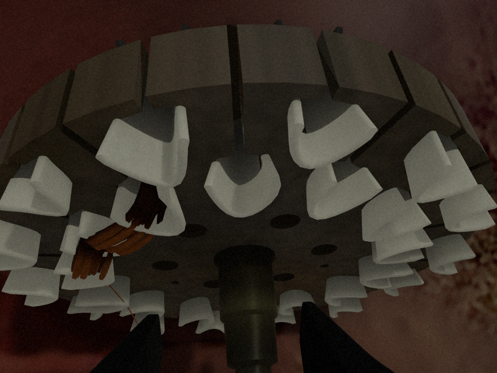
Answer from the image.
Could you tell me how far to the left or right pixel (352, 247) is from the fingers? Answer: 38 millimeters to the right.
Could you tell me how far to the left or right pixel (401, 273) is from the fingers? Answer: 53 millimeters to the right.
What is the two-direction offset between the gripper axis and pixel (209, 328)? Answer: 9 millimeters to the left and 38 millimeters down.
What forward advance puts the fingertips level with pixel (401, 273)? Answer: Around 12 millimeters.
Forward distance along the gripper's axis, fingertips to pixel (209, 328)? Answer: Around 38 millimeters.
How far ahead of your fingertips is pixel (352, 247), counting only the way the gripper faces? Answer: Around 14 millimeters.
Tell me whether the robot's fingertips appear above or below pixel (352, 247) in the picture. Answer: Below.
